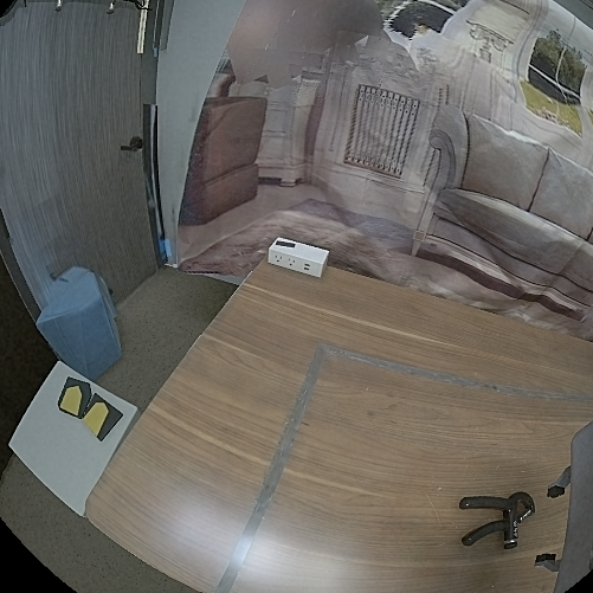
Query: How much more depth does the surface at 269,269 have than the black grip strengthener at 472,537? Round it. Tell me briefly.
Result: Approximately 46 centimeters.
Query: depth of the white box at 303,256
Round it. Answer in a sentence.
Result: The depth is 67 centimeters.
Query: Quick one: depth of the yellow grey slab at 98,410? Round it. Answer in a sentence.
Result: The depth is 83 centimeters.
Query: For this image, is the surface at 111,308 less than 200 centimeters away from the camera? True or false?
Result: true
Query: For this image, determine the depth of the blue box at 69,330. Round it. Tell me briefly.
Result: Roughly 99 centimeters.
Query: Tell me if the surface at 488,432 is beyond 70 centimeters from the camera. True or false?
Result: false
